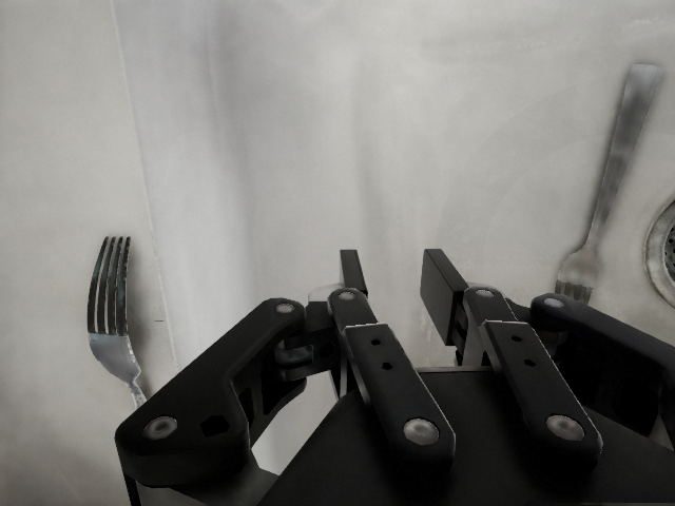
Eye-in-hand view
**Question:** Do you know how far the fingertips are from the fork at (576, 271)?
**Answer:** 22.2 centimeters

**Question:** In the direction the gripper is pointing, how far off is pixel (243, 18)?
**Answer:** 5.3 centimeters

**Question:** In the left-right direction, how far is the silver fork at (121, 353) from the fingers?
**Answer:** left 12.5 centimeters

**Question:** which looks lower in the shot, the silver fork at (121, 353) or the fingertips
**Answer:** the silver fork at (121, 353)

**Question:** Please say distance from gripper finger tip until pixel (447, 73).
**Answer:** 21.3 centimeters

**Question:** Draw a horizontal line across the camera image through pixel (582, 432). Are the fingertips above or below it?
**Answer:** above

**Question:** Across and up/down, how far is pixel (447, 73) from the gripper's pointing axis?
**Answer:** right 7.3 centimeters and up 7.5 centimeters

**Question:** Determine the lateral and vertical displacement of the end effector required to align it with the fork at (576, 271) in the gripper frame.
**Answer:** right 17.0 centimeters and down 6.4 centimeters

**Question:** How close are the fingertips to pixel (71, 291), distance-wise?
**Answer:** 18.0 centimeters

